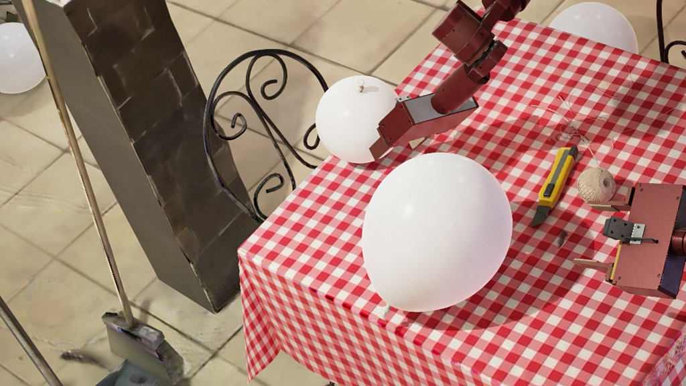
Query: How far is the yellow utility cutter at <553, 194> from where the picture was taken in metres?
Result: 2.15
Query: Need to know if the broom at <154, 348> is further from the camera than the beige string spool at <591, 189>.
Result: Yes
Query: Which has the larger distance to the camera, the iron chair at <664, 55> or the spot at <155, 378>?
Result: spot at <155, 378>
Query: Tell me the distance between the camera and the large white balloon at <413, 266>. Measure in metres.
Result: 1.95
